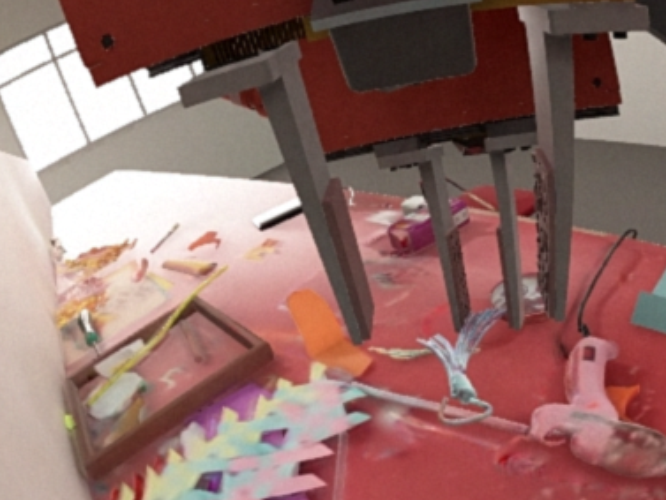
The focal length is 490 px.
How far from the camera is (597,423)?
0.832 feet

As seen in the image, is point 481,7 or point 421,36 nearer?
point 421,36

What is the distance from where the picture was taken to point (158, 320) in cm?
63.1

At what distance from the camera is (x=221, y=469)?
0.352 meters

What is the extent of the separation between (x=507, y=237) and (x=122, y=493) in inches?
14.51

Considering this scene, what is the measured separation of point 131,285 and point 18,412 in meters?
0.552

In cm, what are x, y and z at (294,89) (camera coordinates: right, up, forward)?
(-1.1, 4.5, 13.2)

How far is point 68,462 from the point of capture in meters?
0.384

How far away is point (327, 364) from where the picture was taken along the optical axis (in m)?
0.452

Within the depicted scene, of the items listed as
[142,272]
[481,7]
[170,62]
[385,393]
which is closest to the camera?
[481,7]

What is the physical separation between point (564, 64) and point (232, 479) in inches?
13.61

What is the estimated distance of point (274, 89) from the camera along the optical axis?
0.124 m

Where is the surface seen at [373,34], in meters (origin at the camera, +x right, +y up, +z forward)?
(0.006, 0.036, 0.076)

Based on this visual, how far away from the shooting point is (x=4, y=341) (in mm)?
412

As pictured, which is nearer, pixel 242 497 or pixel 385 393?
pixel 242 497

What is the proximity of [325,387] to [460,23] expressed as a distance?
14.81 inches

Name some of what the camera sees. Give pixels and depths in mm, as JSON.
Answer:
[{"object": "blue tassel", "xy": [463, 350], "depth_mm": 210}, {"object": "orange paper strip", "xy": [311, 310], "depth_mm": 482}, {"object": "pink glue gun", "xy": [629, 447], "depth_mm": 232}]

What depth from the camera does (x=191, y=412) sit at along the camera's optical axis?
44.3 cm
